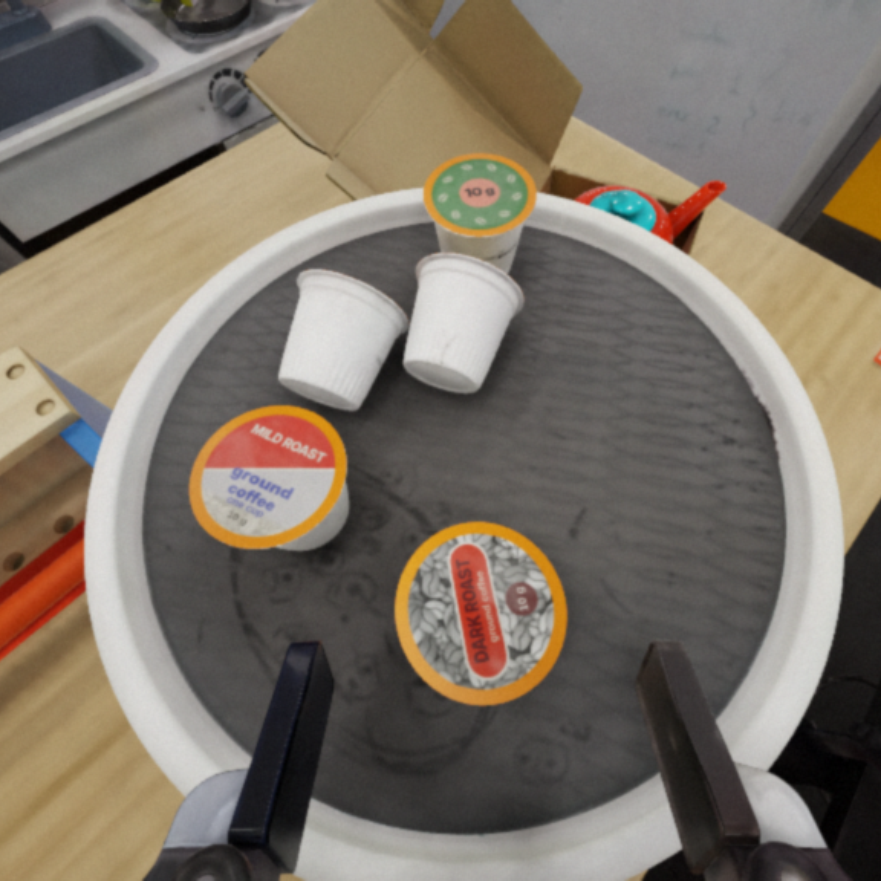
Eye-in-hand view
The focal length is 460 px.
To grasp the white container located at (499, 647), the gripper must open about 5cm.
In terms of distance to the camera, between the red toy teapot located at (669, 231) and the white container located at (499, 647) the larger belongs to the red toy teapot.
